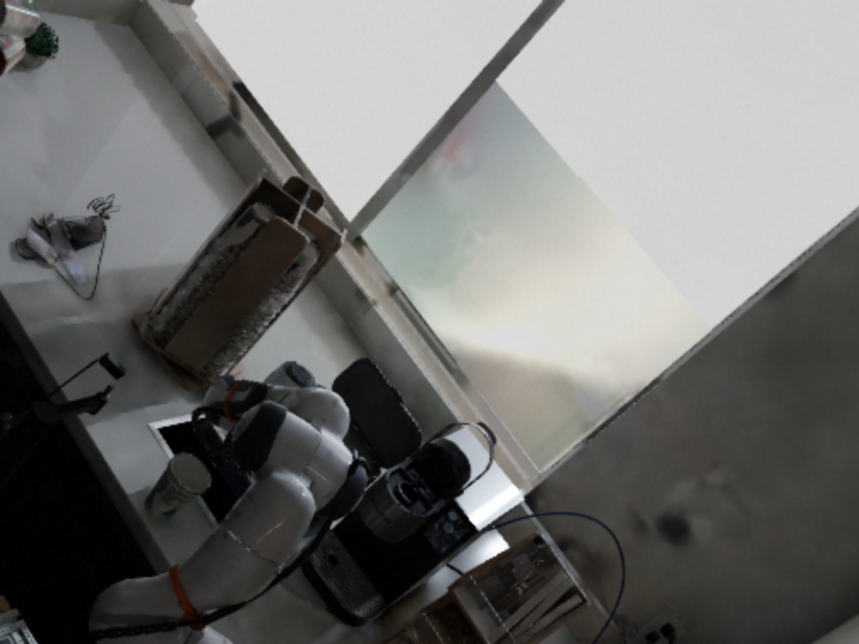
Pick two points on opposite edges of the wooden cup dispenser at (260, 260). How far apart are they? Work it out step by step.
Real size: about 51.3 cm
Endpoints: (167, 368), (320, 191)
Size in the image = sqrt((320 - 167)^2 + (368 - 191)^2) = 234 px
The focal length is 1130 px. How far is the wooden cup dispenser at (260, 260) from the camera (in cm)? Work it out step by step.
Distance from the camera = focal length * real size / size in the image = 1130 * 51.3 / 234 = 247.7 cm
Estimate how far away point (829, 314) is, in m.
2.38
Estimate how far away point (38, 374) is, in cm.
226.9
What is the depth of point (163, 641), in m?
1.56
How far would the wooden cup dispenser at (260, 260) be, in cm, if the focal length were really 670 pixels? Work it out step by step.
Distance from the camera = focal length * real size / size in the image = 670 * 51.3 / 234 = 146.9 cm
